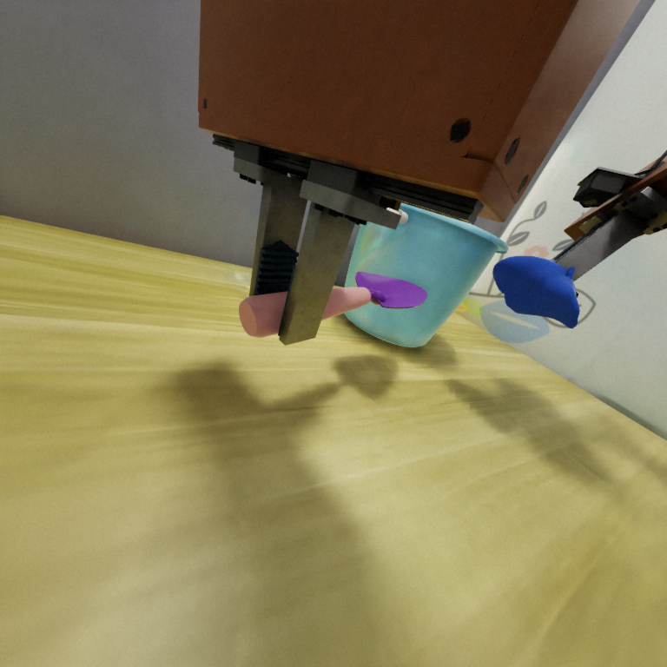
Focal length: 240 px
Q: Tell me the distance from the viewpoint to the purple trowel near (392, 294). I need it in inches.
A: 9.9
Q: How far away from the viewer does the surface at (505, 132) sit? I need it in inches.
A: 1.9
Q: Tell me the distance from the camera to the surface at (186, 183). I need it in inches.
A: 14.0
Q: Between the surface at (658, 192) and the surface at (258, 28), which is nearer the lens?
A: surface at (258, 28)
